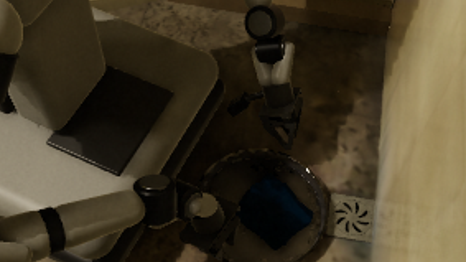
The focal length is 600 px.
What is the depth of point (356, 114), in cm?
136.4
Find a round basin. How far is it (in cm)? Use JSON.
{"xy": [229, 180], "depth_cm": 125.7}
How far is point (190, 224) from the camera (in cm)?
105.1
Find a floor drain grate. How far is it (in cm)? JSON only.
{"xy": [354, 223], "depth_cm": 122.8}
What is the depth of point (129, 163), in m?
1.05
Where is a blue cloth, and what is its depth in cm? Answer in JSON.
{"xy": [275, 211], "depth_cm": 121.7}
